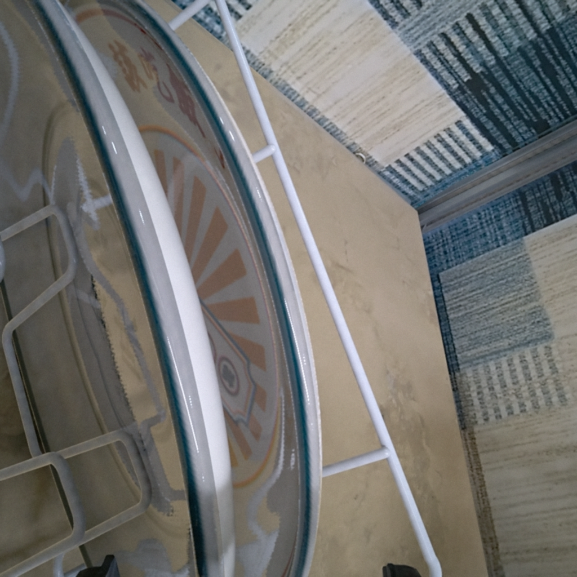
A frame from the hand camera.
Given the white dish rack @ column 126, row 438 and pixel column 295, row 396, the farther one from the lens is the white dish rack @ column 126, row 438.
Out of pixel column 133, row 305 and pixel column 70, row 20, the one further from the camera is pixel column 133, row 305.
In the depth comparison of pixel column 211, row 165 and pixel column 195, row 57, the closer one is pixel column 211, row 165.
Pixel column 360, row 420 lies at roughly 0.439 m from the camera.
